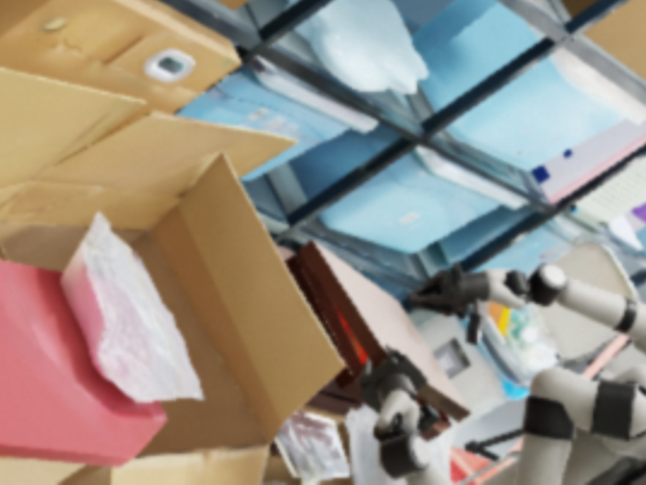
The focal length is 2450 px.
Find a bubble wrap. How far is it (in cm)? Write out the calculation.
Position in the image: (97, 273)
Edges: (88, 231), (157, 400)
Span in pixels = sqrt((157 - 88)**2 + (400 - 231)**2) = 183 px
Physical span ~ 28.0 cm
Distance from the camera = focal length * physical span / span in pixels = 2450 * 28.0 / 183 = 374.9 cm
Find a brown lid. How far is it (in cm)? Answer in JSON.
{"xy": [348, 293], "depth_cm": 418.8}
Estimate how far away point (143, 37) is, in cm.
378.7
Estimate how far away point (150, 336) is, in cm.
378.1
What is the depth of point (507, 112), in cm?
464.2
